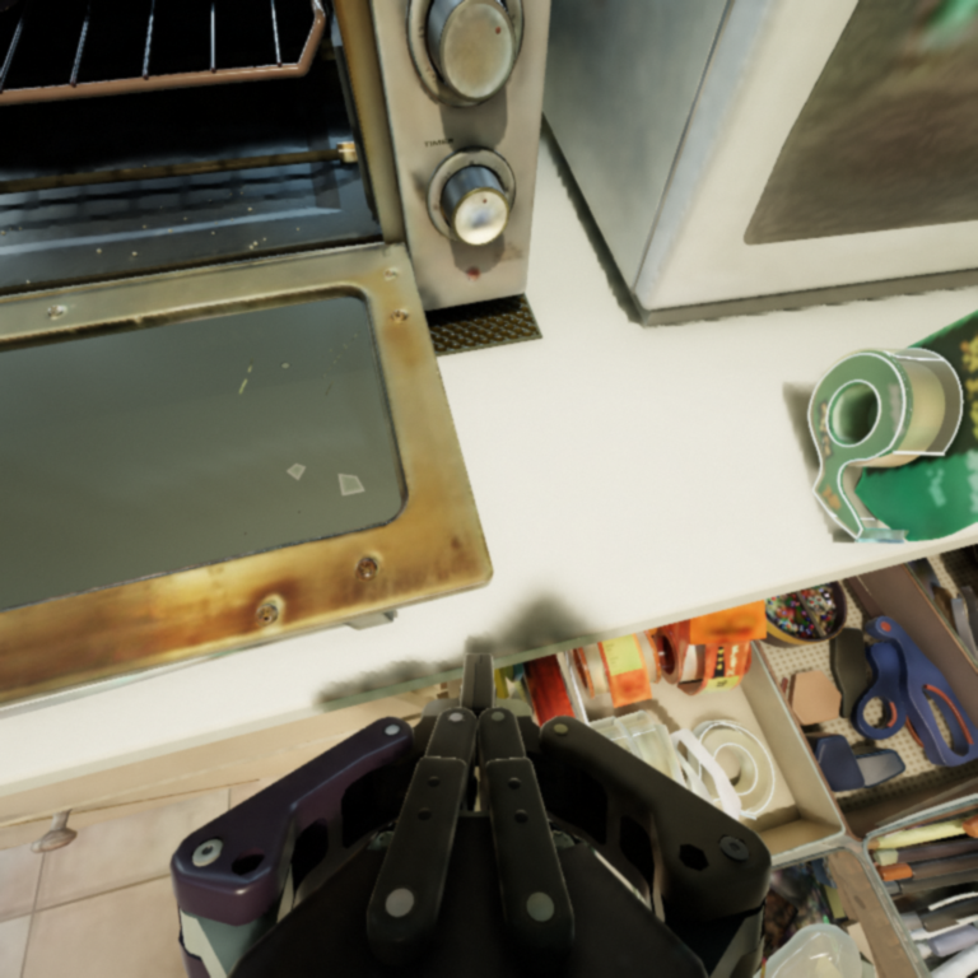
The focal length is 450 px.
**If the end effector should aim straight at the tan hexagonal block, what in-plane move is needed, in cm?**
Right: 27.4cm, down: 12.2cm

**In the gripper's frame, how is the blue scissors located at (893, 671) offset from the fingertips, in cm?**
Right: 34.1cm, down: 10.6cm, forward: 18.1cm

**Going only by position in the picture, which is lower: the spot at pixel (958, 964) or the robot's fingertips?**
The spot at pixel (958, 964)

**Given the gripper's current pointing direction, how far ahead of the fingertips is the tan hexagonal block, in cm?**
17.8cm

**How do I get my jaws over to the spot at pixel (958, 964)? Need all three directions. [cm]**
Right: 29.5cm, down: 23.3cm, forward: 6.4cm

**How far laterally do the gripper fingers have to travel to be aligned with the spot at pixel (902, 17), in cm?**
Right: 15.6cm

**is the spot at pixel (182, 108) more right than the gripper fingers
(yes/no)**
No

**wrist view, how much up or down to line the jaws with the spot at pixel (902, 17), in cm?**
Up: 24.9cm

